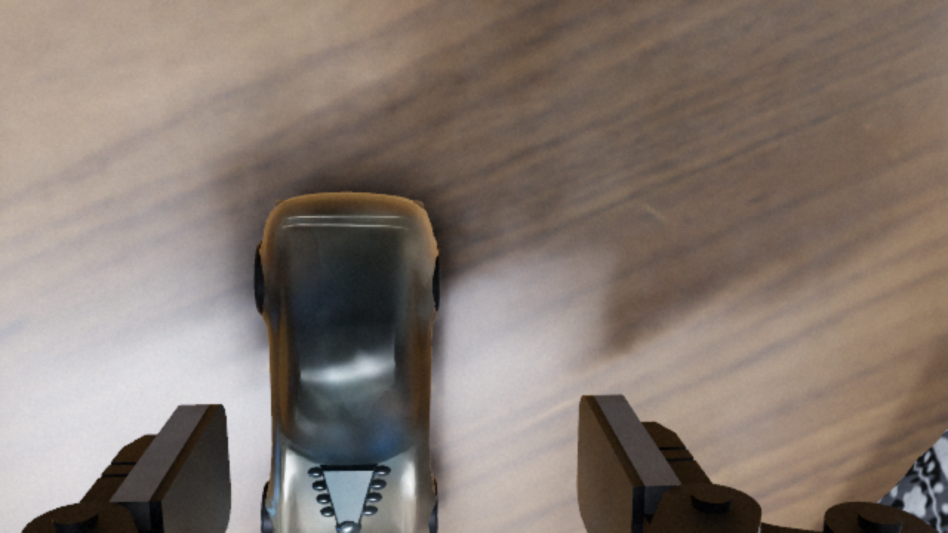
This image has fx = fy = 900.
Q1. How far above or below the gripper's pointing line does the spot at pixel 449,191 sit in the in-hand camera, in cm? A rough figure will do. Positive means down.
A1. -4

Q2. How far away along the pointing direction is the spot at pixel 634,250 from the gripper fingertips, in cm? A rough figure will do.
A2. 4

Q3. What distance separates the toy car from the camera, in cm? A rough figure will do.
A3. 17

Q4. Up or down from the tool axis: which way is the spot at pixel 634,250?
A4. up

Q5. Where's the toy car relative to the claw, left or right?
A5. left

